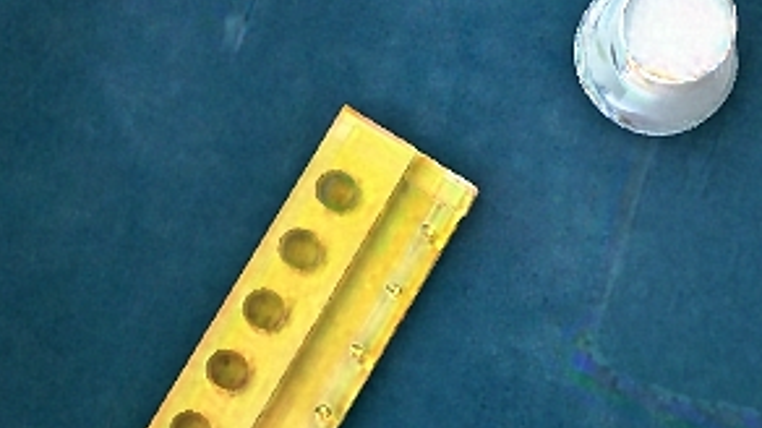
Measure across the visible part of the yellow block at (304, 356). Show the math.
Physical size ~ 7.3 cm
Edges: (222, 306), (359, 389)
Size in the image = sqrt((359 - 222)**2 + (389 - 306)**2) = 160 px
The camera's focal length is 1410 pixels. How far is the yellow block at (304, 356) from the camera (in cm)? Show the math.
Distance from the camera = focal length * physical size / size in the image = 1410 * 7.3 / 160 = 64.3 cm
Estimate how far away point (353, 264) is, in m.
0.65
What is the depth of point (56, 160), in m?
0.67
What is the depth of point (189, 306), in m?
0.66
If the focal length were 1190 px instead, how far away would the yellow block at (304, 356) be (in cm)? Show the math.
Distance from the camera = focal length * physical size / size in the image = 1190 * 7.3 / 160 = 54.3 cm
